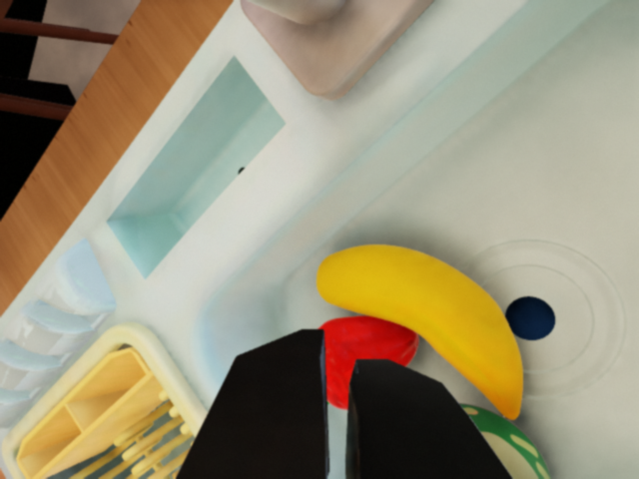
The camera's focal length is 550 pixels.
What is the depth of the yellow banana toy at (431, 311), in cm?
20.8
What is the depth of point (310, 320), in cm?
26.1
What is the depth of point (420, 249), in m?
0.231
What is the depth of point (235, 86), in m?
0.208
